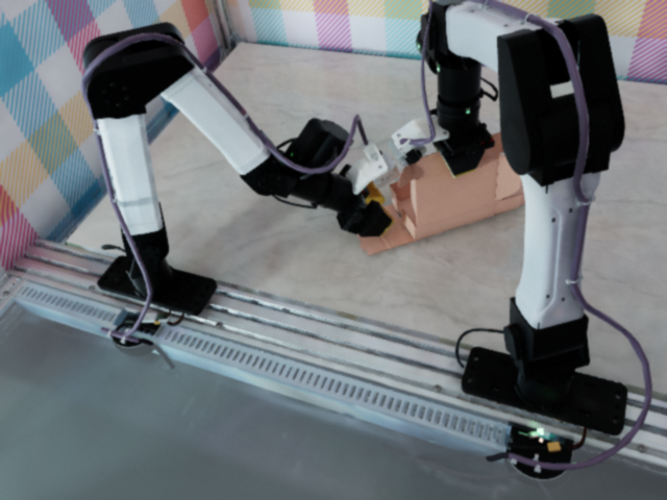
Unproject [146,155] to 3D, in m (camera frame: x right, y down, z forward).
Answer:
(-0.246, -0.124, 0.789)

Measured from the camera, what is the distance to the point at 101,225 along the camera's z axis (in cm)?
113.7

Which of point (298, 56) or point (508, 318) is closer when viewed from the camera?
point (508, 318)

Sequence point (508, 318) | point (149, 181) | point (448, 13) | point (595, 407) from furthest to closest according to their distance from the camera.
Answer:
point (508, 318) > point (149, 181) > point (595, 407) > point (448, 13)

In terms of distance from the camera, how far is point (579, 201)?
0.570 m

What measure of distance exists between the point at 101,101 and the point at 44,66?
47.8 centimetres

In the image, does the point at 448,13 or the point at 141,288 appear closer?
the point at 448,13

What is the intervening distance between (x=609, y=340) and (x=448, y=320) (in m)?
0.223

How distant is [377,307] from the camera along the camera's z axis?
0.930 meters

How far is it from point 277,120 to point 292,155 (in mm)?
411

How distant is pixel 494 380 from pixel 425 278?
216 millimetres

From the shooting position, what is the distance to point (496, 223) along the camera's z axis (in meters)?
1.013

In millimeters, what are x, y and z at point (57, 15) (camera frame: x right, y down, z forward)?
(-495, -422, 1077)

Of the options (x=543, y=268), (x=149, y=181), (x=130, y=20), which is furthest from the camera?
(x=130, y=20)

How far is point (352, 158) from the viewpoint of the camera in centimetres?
117.0

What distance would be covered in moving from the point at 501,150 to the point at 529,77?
40.2 centimetres

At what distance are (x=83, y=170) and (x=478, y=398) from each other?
88.5cm

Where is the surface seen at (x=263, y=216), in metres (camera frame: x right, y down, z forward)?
(-0.129, -0.062, 1.097)

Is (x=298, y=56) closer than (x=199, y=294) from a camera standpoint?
No

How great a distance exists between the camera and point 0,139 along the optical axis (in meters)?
1.021

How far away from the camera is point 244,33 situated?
154.4cm

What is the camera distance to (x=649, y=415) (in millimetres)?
767

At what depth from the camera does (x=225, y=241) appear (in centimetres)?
106.7
